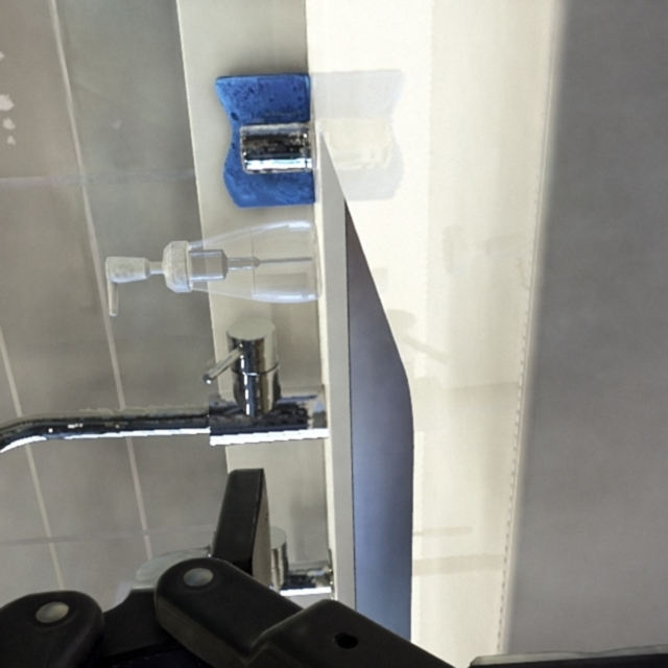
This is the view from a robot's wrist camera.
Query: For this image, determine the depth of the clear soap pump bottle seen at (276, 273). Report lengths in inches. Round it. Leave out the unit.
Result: 26
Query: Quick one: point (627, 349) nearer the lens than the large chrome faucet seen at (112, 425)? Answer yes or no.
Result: Yes.
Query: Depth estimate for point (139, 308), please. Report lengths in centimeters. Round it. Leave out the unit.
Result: 77
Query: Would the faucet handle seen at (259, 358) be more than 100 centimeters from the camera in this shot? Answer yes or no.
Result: No.
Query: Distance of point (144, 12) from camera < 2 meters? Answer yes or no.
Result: Yes.
